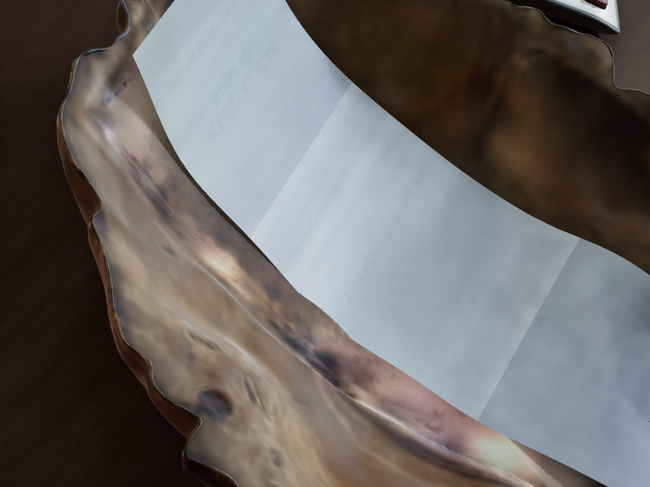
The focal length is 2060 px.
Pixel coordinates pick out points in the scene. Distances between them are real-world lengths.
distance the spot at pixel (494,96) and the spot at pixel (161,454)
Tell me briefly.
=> Around 17.3 centimetres, point to point.
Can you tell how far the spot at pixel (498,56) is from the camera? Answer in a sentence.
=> The depth is 66.1 centimetres.
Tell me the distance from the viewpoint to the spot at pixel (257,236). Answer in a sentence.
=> The camera is 59.4 centimetres from the spot at pixel (257,236).
